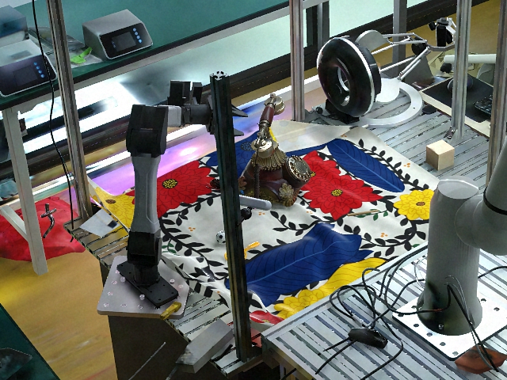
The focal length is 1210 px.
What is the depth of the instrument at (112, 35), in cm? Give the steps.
Actual span ≈ 21.9 cm
Opposite edges: (86, 45), (144, 25)
Apparent span = √((144 − 86)² + (45 − 25)²) = 61 px
Depth = focal length × actual span / apparent span = 1210 × 21.9 / 61 = 434.4 cm
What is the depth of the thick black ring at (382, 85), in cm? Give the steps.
Actual span ≈ 29.1 cm
Opposite edges: (379, 128), (386, 35)
Apparent span = √((386 − 379)² + (128 − 35)²) = 93 px
Depth = focal length × actual span / apparent span = 1210 × 29.1 / 93 = 378.6 cm
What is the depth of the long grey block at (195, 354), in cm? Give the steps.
Actual span ≈ 16.8 cm
Opposite edges: (178, 371), (227, 325)
Apparent span = √((227 − 178)² + (371 − 325)²) = 67 px
Depth = focal length × actual span / apparent span = 1210 × 16.8 / 67 = 303.4 cm
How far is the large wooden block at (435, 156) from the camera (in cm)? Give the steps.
Actual span ≈ 9.6 cm
Opposite edges: (425, 161), (454, 149)
Apparent span = √((454 − 425)² + (161 − 149)²) = 31 px
Depth = focal length × actual span / apparent span = 1210 × 9.6 / 31 = 374.7 cm
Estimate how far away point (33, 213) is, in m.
4.294
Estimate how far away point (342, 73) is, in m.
3.804
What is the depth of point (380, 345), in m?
2.833
